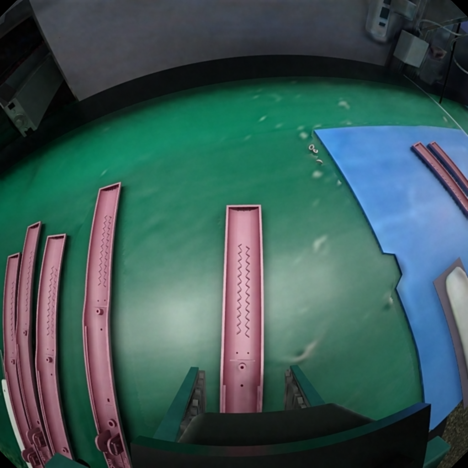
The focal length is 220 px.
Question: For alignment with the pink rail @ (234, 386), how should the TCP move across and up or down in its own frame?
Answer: Move 0.5 cm left and 2.6 cm down.

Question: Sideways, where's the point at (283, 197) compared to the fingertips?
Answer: Maybe 4.0 cm right.

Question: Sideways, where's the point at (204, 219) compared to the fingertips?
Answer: Maybe 3.1 cm left.

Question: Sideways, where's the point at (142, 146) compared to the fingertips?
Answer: Maybe 11.7 cm left.

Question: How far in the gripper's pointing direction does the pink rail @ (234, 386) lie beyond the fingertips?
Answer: Approximately 3.8 cm.

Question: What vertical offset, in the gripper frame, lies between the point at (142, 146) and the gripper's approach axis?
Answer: Around 19.7 cm up, I think.

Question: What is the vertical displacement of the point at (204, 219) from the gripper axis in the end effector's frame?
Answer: Offset is 10.0 cm up.

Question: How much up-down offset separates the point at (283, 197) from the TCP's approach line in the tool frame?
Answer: A correction of 12.1 cm up.

